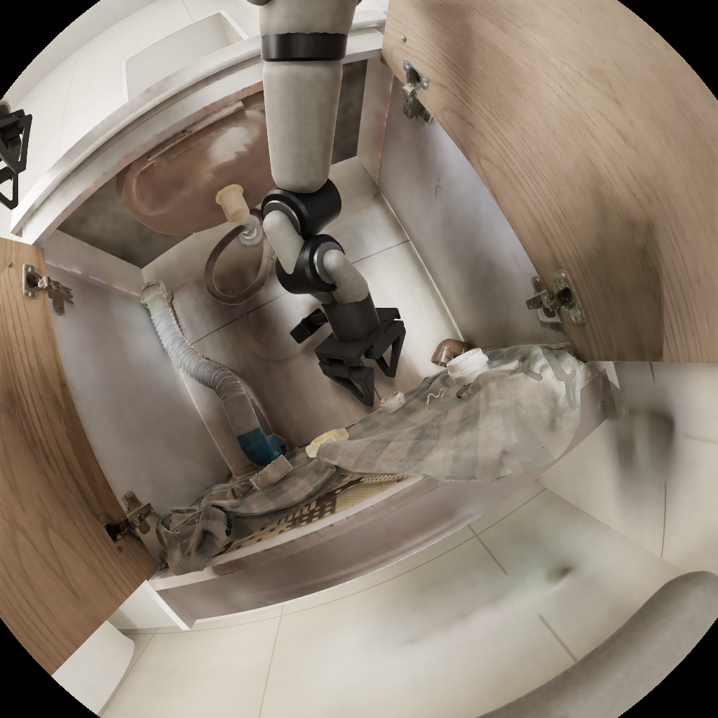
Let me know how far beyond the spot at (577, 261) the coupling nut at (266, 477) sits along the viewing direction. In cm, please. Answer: 11.4
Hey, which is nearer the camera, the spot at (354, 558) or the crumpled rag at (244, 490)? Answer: spot at (354, 558)
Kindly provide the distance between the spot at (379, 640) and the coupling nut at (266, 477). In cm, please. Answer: 33.5
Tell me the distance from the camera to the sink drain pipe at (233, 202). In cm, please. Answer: 31.1
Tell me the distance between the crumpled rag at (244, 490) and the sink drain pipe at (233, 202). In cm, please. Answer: 34.8
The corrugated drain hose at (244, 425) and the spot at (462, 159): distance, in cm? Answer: 44.0
